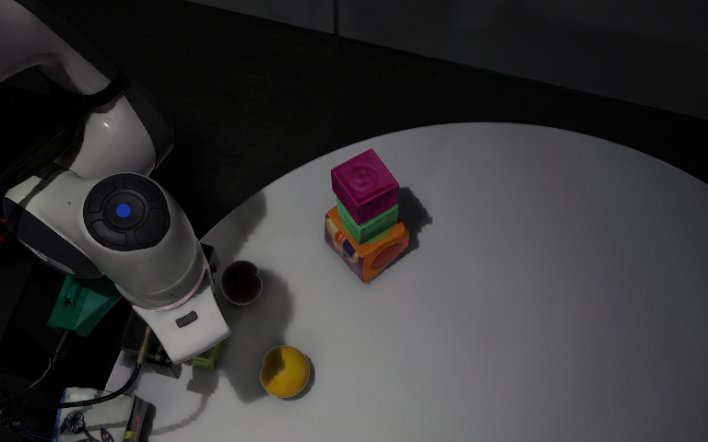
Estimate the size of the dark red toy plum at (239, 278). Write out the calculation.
True span ≈ 5.4 cm
Endpoints: (235, 261), (246, 303)
Apparent span = sqrt((246 - 235)^2 + (303 - 261)^2) = 43 px
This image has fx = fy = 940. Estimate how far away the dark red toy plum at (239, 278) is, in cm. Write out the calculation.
Depth = focal length * true span / apparent span = 940 * 5.4 / 43 = 118.0 cm
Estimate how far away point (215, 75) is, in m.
2.155
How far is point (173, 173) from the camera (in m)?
2.062
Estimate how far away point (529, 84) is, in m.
2.147
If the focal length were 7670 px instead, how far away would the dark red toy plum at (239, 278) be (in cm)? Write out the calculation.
Depth = focal length * true span / apparent span = 7670 * 5.4 / 43 = 963.2 cm
